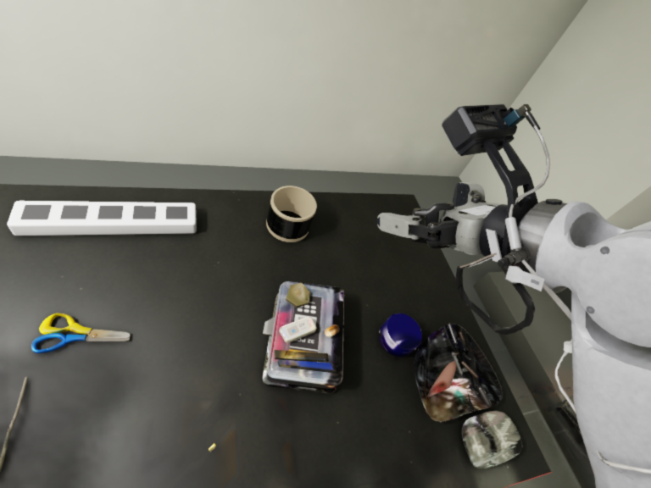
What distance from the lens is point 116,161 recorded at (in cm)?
176.6

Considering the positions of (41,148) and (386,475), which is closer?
(386,475)

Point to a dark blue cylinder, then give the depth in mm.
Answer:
(394,340), 603 mm

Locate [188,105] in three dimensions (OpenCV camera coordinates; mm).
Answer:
(-623, -631, 1618)

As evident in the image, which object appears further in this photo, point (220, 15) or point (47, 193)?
point (220, 15)

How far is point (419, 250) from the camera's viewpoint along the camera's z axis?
800mm

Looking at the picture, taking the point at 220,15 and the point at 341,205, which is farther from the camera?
the point at 220,15

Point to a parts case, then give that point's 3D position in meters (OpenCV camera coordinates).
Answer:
(331,307), at (0.009, 0.107, 0.593)

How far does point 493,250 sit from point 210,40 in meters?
1.50

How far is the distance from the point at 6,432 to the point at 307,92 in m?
1.61

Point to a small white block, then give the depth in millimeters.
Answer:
[308, 327], 549 millimeters

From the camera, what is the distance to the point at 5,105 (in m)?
1.45

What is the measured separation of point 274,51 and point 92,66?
71.7cm

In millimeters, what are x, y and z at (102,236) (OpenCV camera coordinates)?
(-387, -13, 619)

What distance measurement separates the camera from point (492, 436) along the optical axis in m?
0.57

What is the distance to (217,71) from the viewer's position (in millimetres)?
1524

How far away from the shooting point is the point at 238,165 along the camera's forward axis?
6.435 ft

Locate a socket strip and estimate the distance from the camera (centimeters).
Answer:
[109,217], 61.0 centimeters

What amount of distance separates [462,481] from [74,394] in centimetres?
56.3

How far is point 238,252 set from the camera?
0.67 metres

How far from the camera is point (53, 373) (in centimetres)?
47.9
